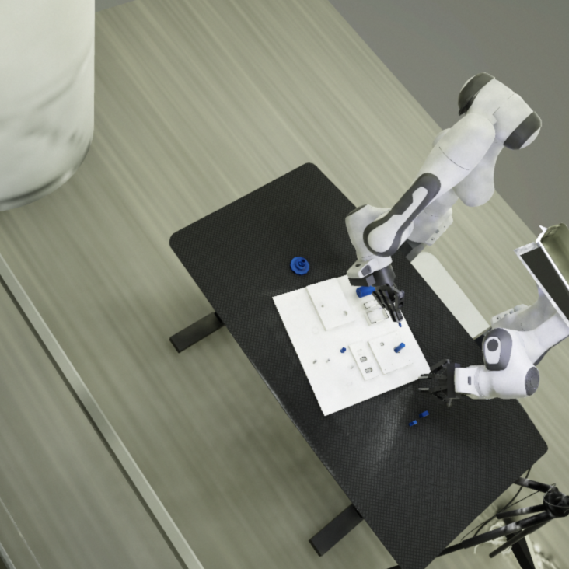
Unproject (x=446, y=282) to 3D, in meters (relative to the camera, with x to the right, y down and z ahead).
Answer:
(0.703, -0.008, 2.770)

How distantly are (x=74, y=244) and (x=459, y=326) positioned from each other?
158.4 cm

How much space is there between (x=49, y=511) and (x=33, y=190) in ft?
4.137

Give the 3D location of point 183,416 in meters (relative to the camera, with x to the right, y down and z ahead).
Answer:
(-0.392, 0.509, 2.461)

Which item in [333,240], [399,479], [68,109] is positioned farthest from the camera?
[68,109]

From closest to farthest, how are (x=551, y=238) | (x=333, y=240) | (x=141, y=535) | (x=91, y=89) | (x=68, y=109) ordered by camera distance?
(x=551, y=238)
(x=333, y=240)
(x=141, y=535)
(x=68, y=109)
(x=91, y=89)

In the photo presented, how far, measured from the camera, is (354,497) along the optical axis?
1.735 m

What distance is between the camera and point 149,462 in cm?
235.7

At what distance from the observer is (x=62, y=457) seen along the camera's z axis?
228.6 centimetres

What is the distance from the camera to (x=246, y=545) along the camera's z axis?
232.0cm

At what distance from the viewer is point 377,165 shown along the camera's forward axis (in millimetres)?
3259

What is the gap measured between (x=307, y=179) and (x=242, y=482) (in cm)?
115.6

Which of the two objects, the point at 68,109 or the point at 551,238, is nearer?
the point at 551,238

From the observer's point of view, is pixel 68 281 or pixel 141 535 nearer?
pixel 141 535

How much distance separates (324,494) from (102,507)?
2.723 ft

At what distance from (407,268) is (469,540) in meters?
0.872

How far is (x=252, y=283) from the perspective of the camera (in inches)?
76.12

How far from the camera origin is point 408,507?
5.780ft

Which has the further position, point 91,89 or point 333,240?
point 91,89

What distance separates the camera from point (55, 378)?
2398 mm

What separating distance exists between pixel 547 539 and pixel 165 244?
6.609 feet

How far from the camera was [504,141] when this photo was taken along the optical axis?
1.571 meters

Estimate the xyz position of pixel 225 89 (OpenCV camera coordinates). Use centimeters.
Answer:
(-30.0, -98.2, 321.4)
